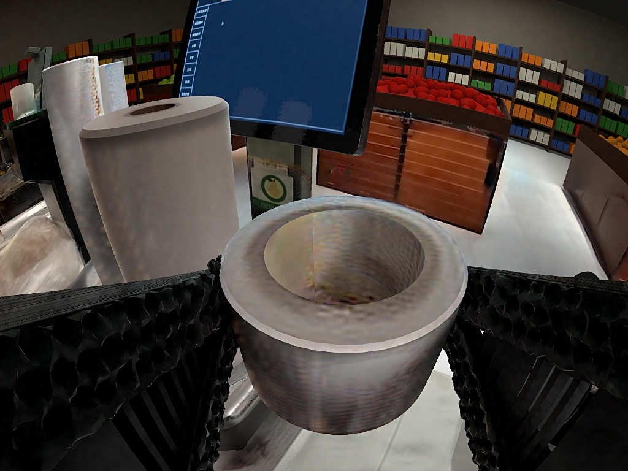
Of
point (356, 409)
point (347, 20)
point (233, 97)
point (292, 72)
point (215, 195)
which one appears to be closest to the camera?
point (356, 409)

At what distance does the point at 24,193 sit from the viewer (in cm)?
76.7

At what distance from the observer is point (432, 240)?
2.99 inches

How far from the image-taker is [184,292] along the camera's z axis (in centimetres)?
5.0

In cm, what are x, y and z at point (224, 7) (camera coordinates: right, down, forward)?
(-13.7, -35.1, 37.6)

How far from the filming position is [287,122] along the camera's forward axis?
0.37 m

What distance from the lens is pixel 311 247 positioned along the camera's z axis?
0.312 ft

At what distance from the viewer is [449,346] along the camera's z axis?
0.246 ft

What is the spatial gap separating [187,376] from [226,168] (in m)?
0.18

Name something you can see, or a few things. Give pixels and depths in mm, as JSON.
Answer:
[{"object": "white tape roll", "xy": [317, 275], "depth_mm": 102}]

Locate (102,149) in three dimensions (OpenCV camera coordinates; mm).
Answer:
(-129, -52, 154)

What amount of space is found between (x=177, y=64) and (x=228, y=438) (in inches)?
22.20

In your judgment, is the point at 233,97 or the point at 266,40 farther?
the point at 233,97

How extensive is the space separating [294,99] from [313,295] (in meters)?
0.32

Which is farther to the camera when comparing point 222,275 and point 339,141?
point 339,141

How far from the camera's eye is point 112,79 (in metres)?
0.29

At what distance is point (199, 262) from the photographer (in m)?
0.22

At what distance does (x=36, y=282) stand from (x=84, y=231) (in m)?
0.42
